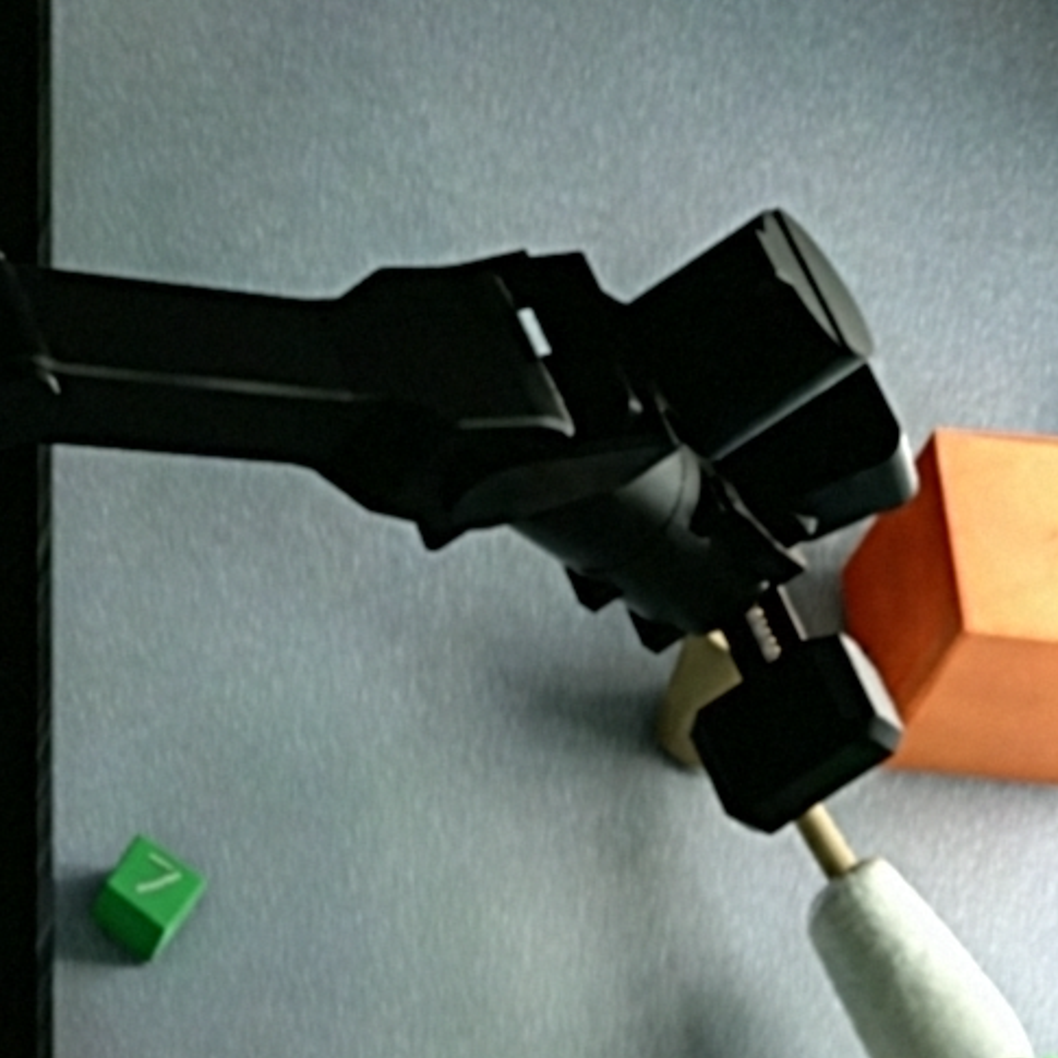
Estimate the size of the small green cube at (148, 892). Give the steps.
Actual size ≈ 3.5 cm
Edge pixels: (117, 937), (174, 858)
Apparent size = sqrt((174 - 117)^2 + (937 - 858)^2) = 97 px
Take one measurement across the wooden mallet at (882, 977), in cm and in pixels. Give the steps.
Actual size ≈ 4.7 cm
Edge pixels: (838, 1001), (953, 940)
Apparent size = sqrt((953 - 838)^2 + (1001 - 940)^2) = 130 px
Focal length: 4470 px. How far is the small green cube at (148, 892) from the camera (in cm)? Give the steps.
Distance = focal length * actual size / apparent size = 4470 * 3.5 / 97 = 161.3 cm
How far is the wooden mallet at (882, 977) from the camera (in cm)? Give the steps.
Distance = focal length * actual size / apparent size = 4470 * 4.7 / 130 = 161.6 cm
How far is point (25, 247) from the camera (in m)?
2.315
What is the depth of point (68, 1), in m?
1.857
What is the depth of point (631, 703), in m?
1.731
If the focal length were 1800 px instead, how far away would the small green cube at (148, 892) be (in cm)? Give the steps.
Distance = focal length * actual size / apparent size = 1800 * 3.5 / 97 = 64.9 cm
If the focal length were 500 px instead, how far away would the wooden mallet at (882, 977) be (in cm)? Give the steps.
Distance = focal length * actual size / apparent size = 500 * 4.7 / 130 = 18.1 cm
